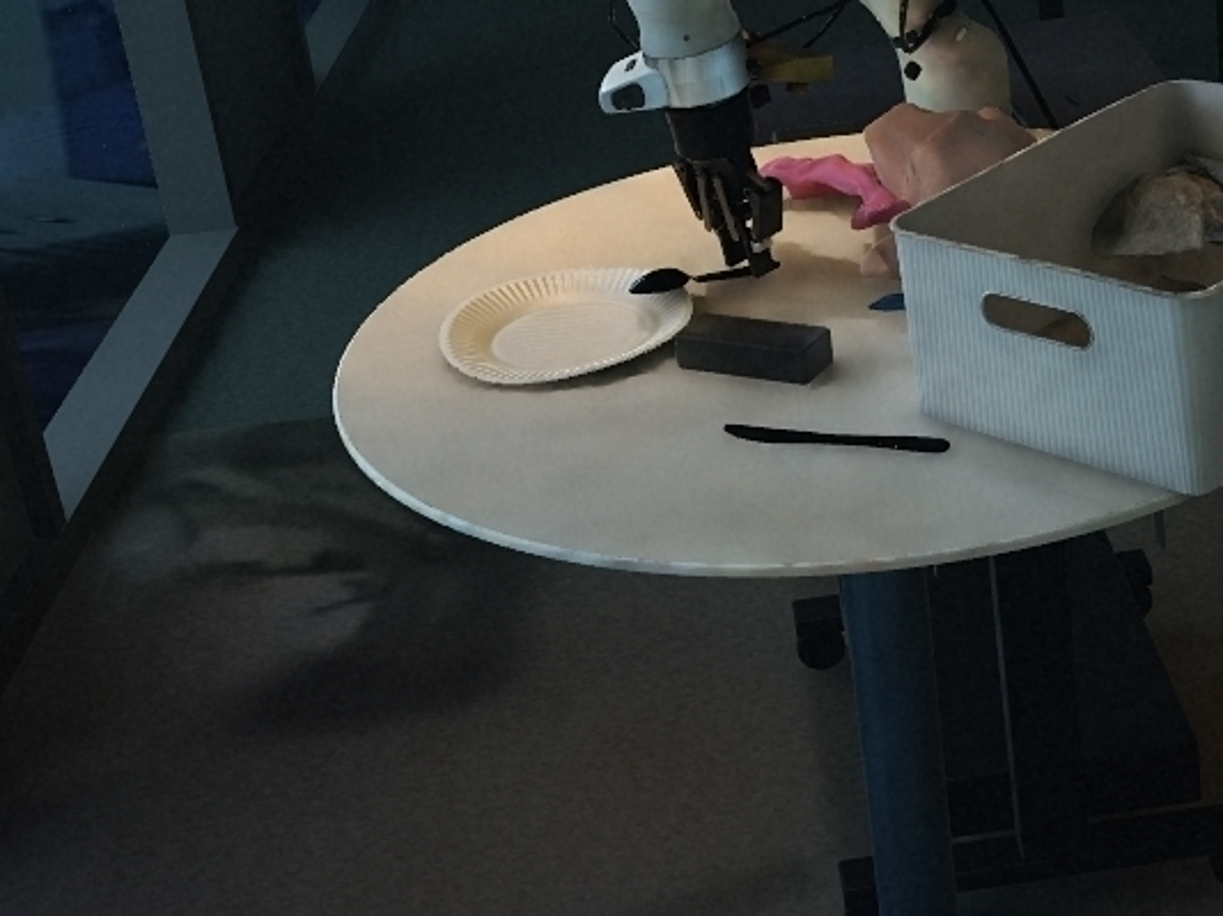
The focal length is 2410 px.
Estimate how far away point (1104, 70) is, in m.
3.235
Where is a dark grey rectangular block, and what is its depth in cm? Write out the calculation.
Position in the image: (707, 347)
Edges: (675, 339), (832, 358)
Size in the image = sqrt((832 - 675)^2 + (358 - 339)^2) = 158 px
Real size: about 13.4 cm
Depth = focal length * real size / size in the image = 2410 * 13.4 / 158 = 204.4 cm
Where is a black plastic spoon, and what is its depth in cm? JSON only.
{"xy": [641, 285], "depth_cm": 212.6}
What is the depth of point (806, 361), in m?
1.959
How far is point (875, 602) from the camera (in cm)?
219.1
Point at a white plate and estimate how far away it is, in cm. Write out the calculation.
Position in the image: (549, 320)
Edges: (440, 348), (690, 298)
Size in the image = sqrt((690 - 440)^2 + (348 - 298)^2) = 255 px
Real size: about 22.4 cm
Depth = focal length * real size / size in the image = 2410 * 22.4 / 255 = 211.7 cm
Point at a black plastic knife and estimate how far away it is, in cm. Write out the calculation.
Position in the image: (808, 437)
Edges: (727, 432), (949, 446)
Size in the image = sqrt((949 - 727)^2 + (446 - 432)^2) = 222 px
Real size: about 18.2 cm
Depth = focal length * real size / size in the image = 2410 * 18.2 / 222 = 197.6 cm
